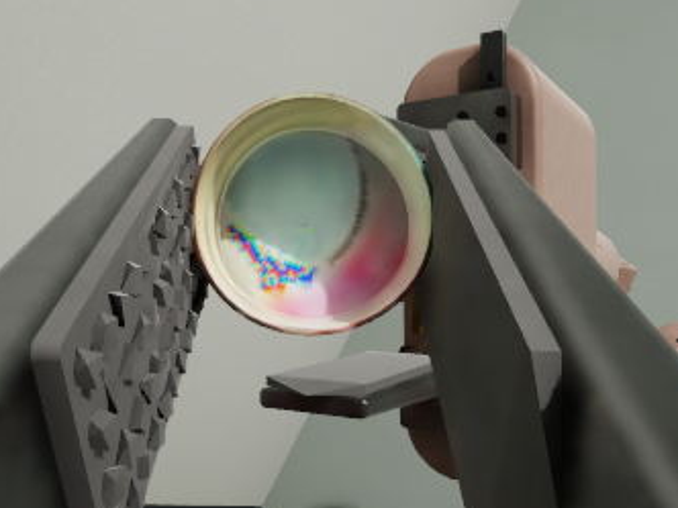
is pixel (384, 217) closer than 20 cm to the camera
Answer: yes
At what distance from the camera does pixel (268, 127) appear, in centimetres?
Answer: 9.0 cm
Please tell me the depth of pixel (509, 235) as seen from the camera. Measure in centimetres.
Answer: 5.7 cm
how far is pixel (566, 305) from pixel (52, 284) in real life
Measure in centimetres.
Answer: 3.7 cm
